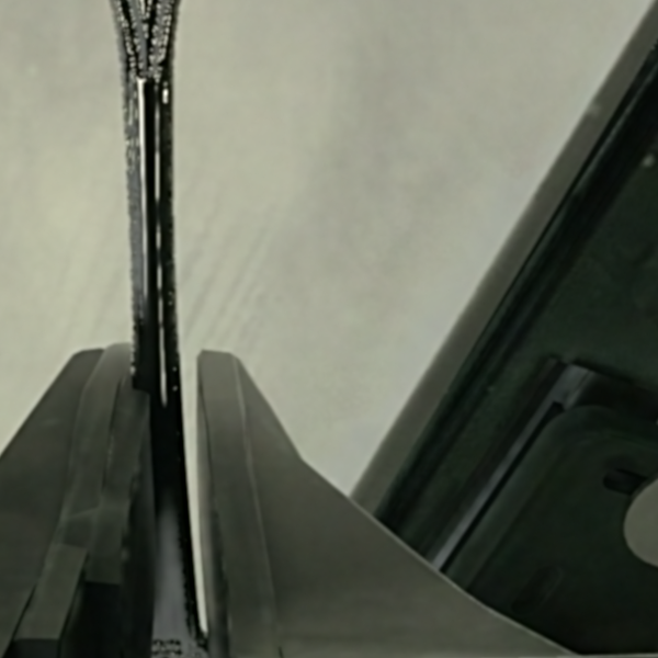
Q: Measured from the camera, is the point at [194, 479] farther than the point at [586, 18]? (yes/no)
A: yes
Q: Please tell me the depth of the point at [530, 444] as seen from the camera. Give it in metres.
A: about 0.307 metres
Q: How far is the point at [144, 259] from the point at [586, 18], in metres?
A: about 0.149 metres
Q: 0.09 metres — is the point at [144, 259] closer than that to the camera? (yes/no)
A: no
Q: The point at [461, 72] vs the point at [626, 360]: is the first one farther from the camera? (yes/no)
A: no
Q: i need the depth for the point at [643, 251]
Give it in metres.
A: about 0.277 metres
